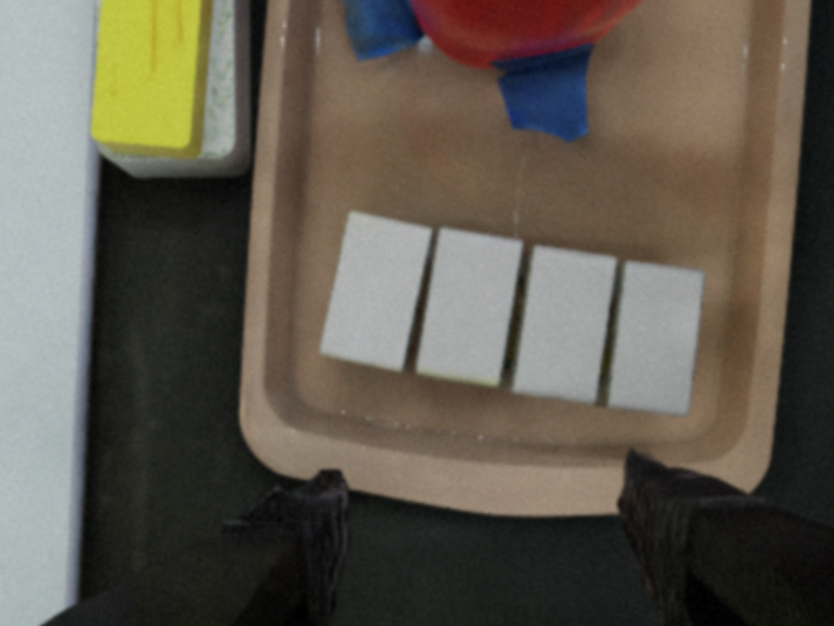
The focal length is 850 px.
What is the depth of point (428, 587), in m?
0.249
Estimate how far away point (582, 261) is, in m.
0.209
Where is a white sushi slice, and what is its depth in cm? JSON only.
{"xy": [484, 263], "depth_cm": 20.9}
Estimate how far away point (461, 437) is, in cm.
24.6
